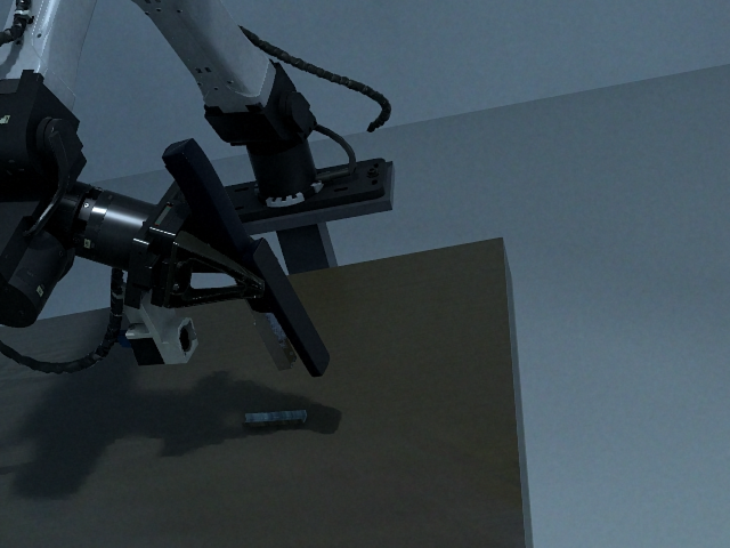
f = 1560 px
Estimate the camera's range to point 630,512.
About 2.24 meters from the camera.
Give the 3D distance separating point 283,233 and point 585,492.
It comes to 0.88 meters.
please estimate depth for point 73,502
It's 1.28 meters away.
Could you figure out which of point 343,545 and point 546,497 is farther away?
Point 546,497, I'd say.
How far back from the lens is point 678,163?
Its depth is about 3.06 meters.
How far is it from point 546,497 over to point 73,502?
Somewhere around 1.16 meters.
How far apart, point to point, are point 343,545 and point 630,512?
Approximately 1.16 meters.
